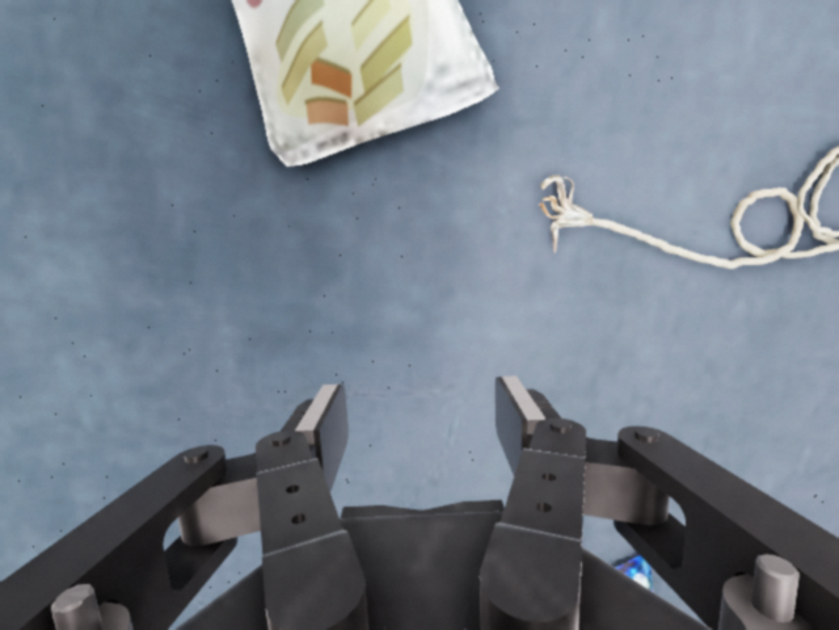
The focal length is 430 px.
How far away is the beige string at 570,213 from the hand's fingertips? 14.0 centimetres
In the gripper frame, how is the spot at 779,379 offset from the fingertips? Right by 21.3 centimetres; down by 2.7 centimetres; forward by 10.1 centimetres
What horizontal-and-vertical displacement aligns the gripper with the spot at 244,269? Left by 9.5 centimetres; up by 3.9 centimetres
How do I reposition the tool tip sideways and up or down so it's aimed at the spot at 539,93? Right by 6.0 centimetres; up by 12.6 centimetres
